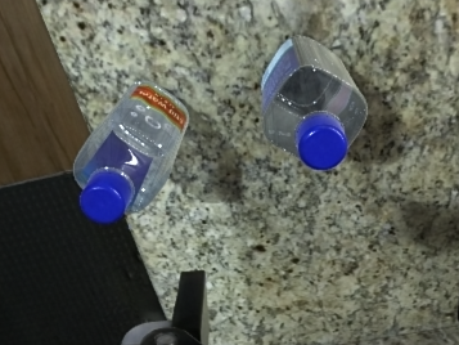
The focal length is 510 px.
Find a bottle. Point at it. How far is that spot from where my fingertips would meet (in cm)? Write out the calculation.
Where the fingertips would meet: pixel (326, 278), depth ≈ 17.0 cm
Bottle: pixel (118, 146), depth ≈ 35.9 cm
Ahead = object depth − fingertip depth = 35.9 − 17.0 = 18.9 cm
Right of the fingertips ≈ -11.4 cm
Down from the fingertips ≈ -6.7 cm
Straight-line distance = √(ahead² + right² + down²) = √(18.9² + (-11.4)² + (-6.7)²) = 23.1 cm
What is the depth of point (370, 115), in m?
0.485
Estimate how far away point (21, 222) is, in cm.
163.4
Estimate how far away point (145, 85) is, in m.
0.453
